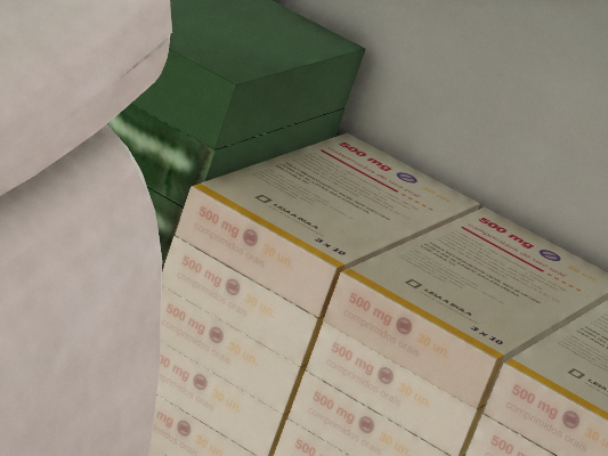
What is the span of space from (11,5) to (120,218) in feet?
0.128

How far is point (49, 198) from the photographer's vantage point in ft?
1.007

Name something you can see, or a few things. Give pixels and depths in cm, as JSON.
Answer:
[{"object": "white medicine box", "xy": [223, 294], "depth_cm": 84.6}]

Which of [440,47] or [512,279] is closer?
[512,279]

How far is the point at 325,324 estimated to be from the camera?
826 millimetres

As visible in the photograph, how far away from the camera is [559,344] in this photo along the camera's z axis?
0.821m

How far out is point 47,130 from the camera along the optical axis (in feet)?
0.955

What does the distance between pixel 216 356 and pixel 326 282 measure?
62 mm

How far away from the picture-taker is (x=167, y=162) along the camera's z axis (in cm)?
87.0

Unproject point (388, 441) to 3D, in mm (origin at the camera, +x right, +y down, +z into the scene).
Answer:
(32, 81, 822)

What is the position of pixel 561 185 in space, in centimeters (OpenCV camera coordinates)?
(10.8, -1.8, 90.8)

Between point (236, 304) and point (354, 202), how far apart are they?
0.240 ft

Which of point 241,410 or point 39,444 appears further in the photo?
point 241,410

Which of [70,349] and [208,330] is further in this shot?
[208,330]

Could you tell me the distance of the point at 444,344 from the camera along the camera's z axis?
801 mm

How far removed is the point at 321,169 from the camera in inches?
35.60

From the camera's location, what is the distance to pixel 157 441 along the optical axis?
2.878 feet

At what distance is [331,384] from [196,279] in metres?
0.069
